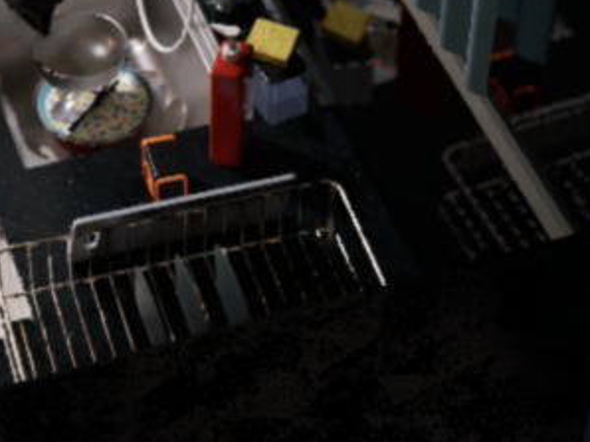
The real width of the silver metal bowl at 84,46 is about 0.6 ft.
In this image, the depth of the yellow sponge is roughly 11.5 ft.
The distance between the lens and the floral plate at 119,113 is 12.7 ft.
